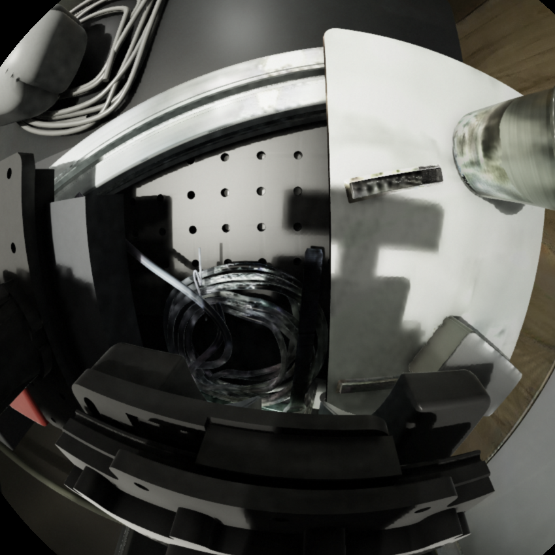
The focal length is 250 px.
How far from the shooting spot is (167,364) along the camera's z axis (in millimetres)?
45

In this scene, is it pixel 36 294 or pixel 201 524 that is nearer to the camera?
pixel 201 524

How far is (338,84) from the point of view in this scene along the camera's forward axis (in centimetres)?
10.1

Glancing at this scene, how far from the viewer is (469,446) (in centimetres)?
42.4

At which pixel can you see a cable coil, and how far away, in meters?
(205, 292), 0.165 meters

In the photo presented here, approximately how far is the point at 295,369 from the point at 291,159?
0.150 meters

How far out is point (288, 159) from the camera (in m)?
0.160

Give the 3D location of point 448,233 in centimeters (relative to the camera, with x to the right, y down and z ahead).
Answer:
(10.3, -2.7, 12.7)

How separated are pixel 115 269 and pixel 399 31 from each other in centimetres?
28.8

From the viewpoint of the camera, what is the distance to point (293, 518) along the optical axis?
0.021m

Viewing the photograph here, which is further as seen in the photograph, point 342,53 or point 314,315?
point 314,315

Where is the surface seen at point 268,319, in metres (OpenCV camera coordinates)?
(-0.007, 0.030, 0.180)

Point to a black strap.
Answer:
(312,278)

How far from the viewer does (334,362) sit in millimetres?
151

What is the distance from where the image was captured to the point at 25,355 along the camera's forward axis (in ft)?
0.275

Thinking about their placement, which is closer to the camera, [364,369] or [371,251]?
[371,251]

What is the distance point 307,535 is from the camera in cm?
2.3

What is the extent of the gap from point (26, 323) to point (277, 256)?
0.560 ft

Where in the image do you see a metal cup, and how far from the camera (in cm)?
(522,141), 5.9 cm

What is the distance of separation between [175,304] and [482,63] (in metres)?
0.903
